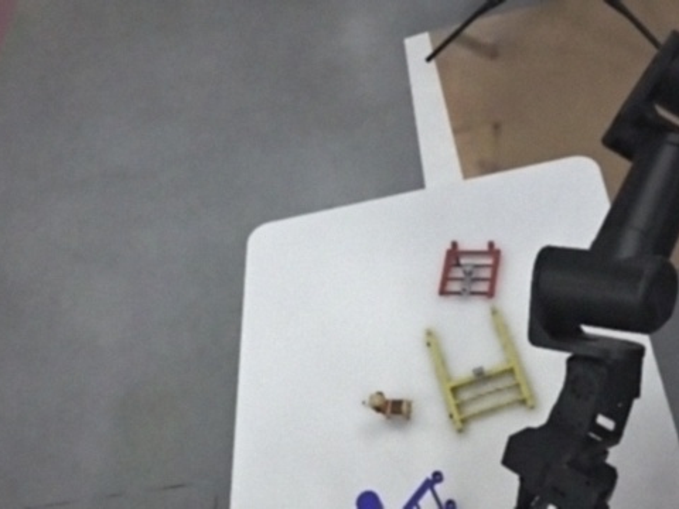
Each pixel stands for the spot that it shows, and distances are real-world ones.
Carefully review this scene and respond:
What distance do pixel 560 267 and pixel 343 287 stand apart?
1.977 feet

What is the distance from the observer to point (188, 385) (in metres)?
2.46

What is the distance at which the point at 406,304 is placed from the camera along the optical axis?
1.40 m

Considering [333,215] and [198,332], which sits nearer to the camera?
[333,215]

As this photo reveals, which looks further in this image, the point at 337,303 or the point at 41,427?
the point at 41,427

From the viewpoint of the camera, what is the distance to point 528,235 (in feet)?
4.65

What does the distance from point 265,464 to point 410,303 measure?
0.33 metres

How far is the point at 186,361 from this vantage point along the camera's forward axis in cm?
252.0

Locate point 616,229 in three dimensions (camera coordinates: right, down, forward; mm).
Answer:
(271, -24, 896)

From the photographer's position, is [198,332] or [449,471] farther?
[198,332]

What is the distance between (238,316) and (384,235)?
44.93 inches

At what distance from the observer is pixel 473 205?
148.8 centimetres

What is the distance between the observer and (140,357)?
8.463 ft

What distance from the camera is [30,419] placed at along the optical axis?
255.5 cm

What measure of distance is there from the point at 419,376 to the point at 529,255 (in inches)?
10.23

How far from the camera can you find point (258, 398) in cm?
136.8

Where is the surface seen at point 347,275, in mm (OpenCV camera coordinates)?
(12, 33, 1472)
